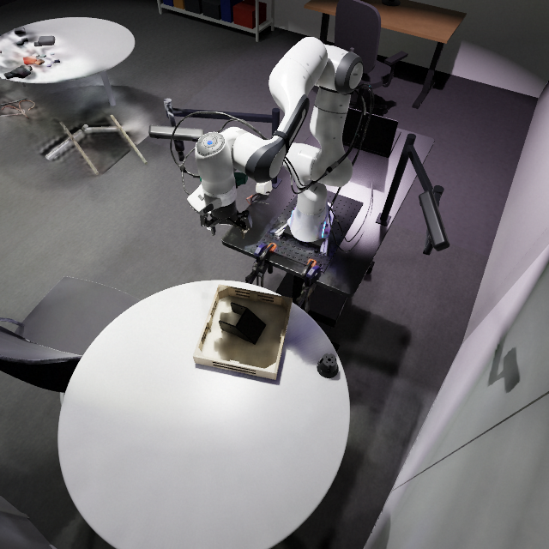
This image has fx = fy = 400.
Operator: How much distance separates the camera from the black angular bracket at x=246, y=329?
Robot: 1.38 m
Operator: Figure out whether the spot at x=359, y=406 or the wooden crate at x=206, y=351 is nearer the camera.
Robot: the wooden crate at x=206, y=351
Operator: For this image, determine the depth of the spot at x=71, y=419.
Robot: 1.23 m
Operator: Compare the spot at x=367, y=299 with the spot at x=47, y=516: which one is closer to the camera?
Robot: the spot at x=47, y=516
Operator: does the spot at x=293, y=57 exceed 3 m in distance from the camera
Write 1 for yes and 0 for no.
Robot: 0
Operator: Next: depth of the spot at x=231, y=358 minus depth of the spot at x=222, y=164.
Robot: 0.41 m
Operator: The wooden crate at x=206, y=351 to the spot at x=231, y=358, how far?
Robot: 0.09 m
